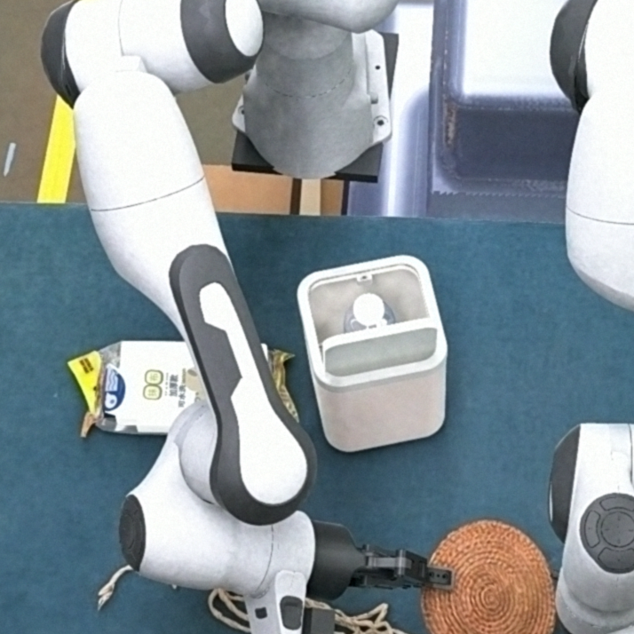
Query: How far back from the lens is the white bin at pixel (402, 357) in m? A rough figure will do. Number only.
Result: 2.5
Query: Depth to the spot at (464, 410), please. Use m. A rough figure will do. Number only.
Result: 2.6
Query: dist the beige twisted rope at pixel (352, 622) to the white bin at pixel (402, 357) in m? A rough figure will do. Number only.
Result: 0.3
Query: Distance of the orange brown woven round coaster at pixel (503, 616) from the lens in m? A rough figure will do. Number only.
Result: 2.4
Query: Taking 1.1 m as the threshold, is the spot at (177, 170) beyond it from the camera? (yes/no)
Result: yes
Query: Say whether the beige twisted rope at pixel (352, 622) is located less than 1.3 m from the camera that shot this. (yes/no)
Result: no
